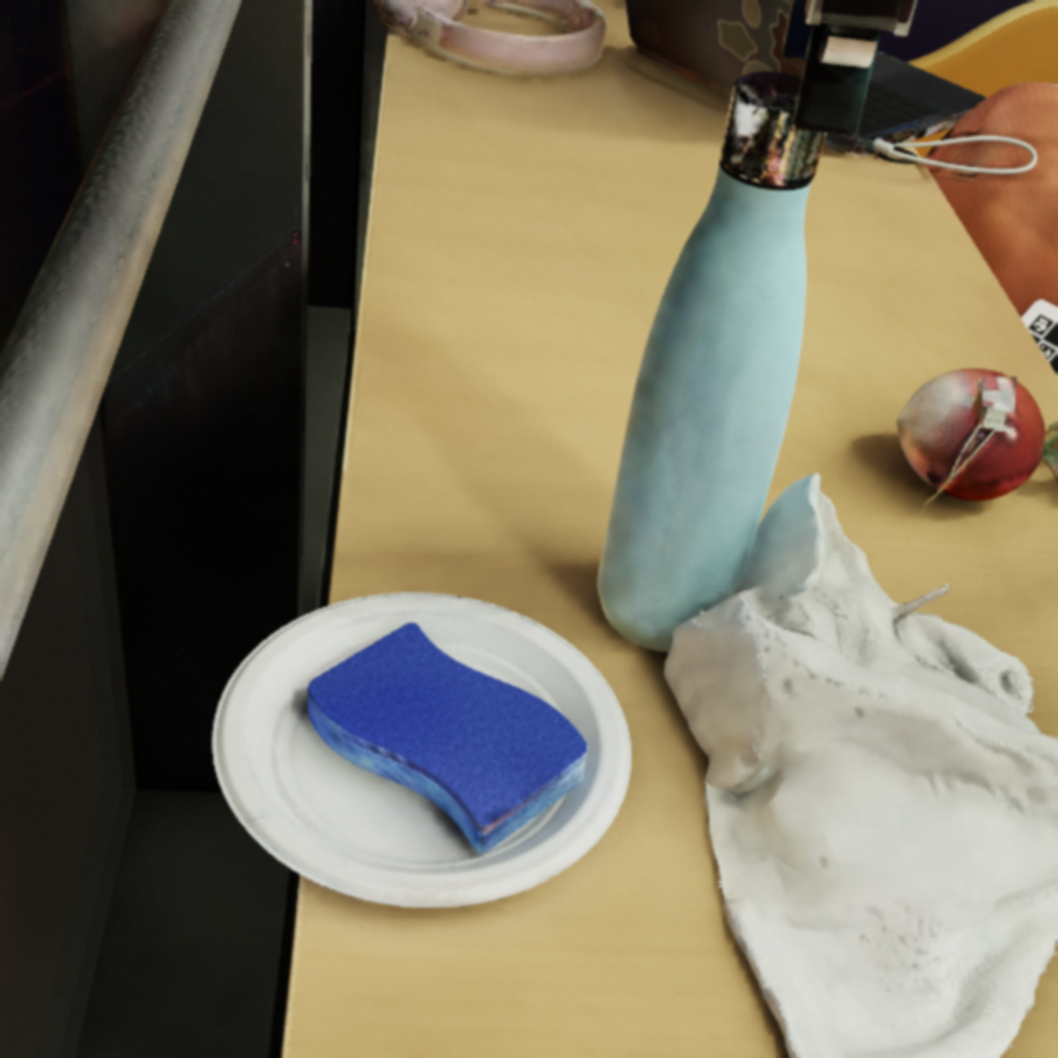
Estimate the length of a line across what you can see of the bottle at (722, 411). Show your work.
Physical size ≈ 6.6 cm
Endpoints: (633, 391), (785, 426)
Size in the image = sqrt((785 - 633)^2 + (426 - 391)^2) = 156 px
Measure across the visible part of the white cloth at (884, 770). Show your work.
Physical size ≈ 13.6 cm
Endpoints: (707, 816), (1039, 731)
Size in the image = sqrt((1039 - 707)^2 + (816 - 731)^2) = 343 px
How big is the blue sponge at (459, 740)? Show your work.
Physical size ≈ 11.0 cm
Endpoints: (345, 659), (550, 804)
Size in the image = sqrt((550 - 345)^2 + (804 - 659)^2) = 251 px
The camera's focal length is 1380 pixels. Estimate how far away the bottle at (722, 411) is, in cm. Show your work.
Distance = focal length * physical size / size in the image = 1380 * 6.6 / 156 = 58.4 cm
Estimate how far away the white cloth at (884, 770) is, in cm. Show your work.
Distance = focal length * physical size / size in the image = 1380 * 13.6 / 343 = 54.7 cm
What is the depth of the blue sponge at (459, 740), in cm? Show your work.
Distance = focal length * physical size / size in the image = 1380 * 11.0 / 251 = 60.5 cm
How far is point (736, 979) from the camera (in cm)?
51.9
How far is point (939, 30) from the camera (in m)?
2.001
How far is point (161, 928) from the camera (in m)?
1.316
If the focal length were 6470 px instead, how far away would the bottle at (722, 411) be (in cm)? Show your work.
Distance = focal length * physical size / size in the image = 6470 * 6.6 / 156 = 273.7 cm
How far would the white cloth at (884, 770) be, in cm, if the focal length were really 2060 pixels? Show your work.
Distance = focal length * physical size / size in the image = 2060 * 13.6 / 343 = 81.7 cm
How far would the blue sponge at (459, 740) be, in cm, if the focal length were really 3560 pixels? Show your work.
Distance = focal length * physical size / size in the image = 3560 * 11.0 / 251 = 156.0 cm
